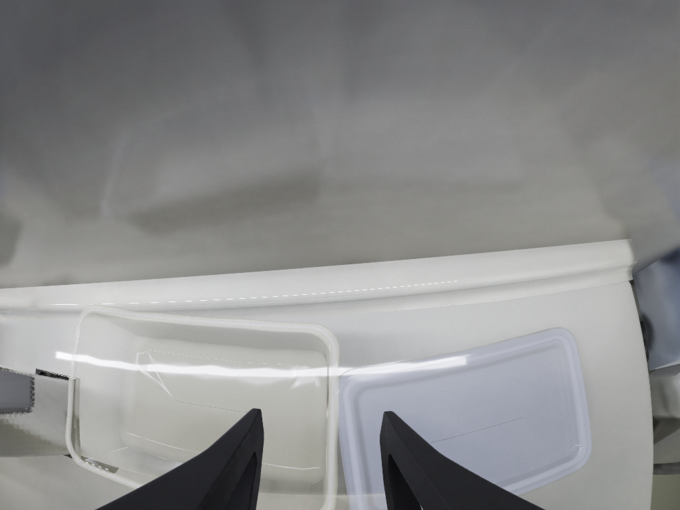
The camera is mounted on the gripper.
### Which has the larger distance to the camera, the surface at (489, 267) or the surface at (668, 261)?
the surface at (668, 261)

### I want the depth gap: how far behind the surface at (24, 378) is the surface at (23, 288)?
approx. 5.9 centimetres

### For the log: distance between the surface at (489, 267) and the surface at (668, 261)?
approx. 24.9 centimetres

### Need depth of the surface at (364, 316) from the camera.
approx. 16.8 centimetres

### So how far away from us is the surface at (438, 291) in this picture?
approx. 16.4 centimetres

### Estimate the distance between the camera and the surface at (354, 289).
approx. 16.3 centimetres

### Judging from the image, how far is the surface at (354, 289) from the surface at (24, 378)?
approx. 19.6 centimetres

